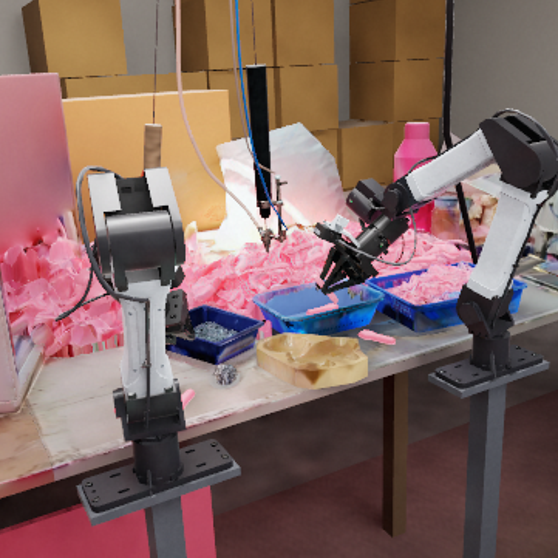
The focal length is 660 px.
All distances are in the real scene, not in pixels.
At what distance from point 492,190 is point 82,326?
130.3 cm

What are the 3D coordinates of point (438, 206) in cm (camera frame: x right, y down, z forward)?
(45.7, -20.9, 191.0)

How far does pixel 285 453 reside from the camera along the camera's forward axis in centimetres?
222.9

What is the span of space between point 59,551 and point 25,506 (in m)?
0.853

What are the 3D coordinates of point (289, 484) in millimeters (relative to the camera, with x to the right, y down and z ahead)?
(33, 641, 2063)

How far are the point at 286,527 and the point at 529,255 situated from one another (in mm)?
1027

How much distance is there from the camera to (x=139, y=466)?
869 mm

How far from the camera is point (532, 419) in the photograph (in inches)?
93.91

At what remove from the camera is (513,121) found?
108.2 cm

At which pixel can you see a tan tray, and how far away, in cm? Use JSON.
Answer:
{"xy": [323, 353], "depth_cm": 125.2}

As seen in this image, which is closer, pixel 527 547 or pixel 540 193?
pixel 540 193

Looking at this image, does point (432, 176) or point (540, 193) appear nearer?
point (540, 193)

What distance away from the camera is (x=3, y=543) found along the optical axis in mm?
1184

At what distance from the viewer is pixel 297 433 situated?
234.9 centimetres

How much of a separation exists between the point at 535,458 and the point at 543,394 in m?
0.459

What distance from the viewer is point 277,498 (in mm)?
1996

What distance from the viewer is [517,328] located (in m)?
1.403

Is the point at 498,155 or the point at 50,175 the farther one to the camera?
the point at 50,175
